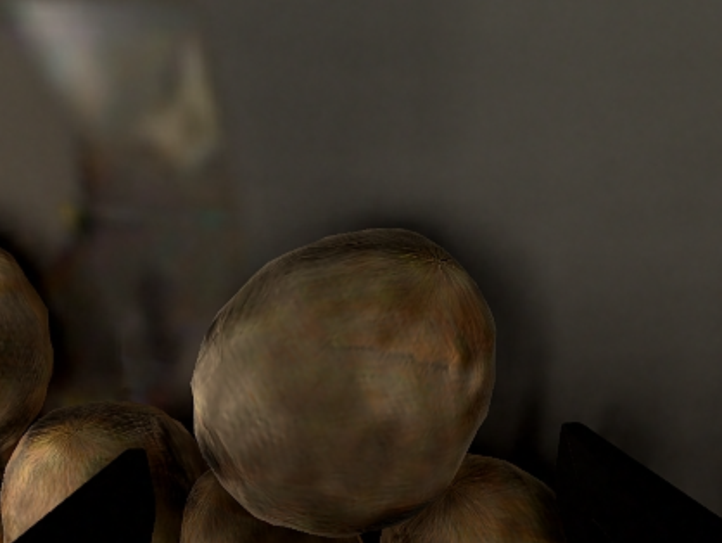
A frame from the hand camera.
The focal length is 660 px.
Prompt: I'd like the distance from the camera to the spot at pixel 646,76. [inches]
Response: Roughly 3.8 inches

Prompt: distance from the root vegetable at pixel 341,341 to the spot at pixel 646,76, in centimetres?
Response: Roughly 5.9 centimetres

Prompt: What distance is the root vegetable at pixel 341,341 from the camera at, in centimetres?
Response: Roughly 9.1 centimetres

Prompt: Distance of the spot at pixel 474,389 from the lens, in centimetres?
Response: Roughly 9.9 centimetres

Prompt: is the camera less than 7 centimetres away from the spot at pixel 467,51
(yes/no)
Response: No

